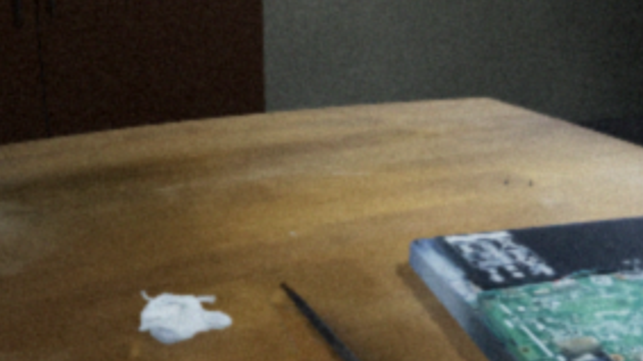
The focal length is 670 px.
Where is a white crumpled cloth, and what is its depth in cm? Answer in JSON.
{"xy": [180, 312], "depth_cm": 41.8}
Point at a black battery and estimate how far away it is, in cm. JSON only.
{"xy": [496, 271], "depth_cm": 44.2}
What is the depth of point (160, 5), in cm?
187.2
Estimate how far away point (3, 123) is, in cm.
181.7
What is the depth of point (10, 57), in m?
1.756
